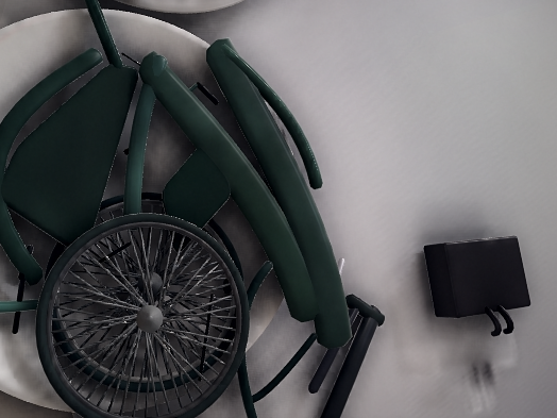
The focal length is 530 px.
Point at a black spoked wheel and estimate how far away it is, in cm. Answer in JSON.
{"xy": [152, 315], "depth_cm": 16.4}
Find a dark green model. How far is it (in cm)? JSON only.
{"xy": [80, 151], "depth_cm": 17.3}
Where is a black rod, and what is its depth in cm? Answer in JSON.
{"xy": [337, 396], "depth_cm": 19.9}
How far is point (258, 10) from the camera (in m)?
0.227
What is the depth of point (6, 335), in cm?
16.0
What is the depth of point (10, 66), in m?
0.175
